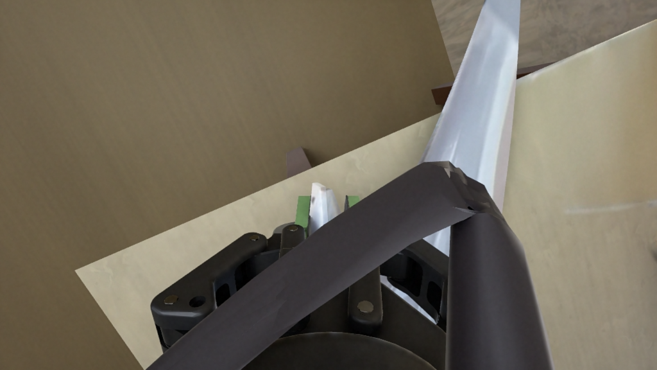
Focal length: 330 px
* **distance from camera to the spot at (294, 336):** 81 millimeters
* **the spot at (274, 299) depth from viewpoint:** 63 millimeters
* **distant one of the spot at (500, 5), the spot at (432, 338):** The spot at (500, 5)
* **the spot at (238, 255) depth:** 150 millimeters
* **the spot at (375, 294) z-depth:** 120 millimeters
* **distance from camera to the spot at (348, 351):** 76 millimeters
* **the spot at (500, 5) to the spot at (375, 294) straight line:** 266 millimeters
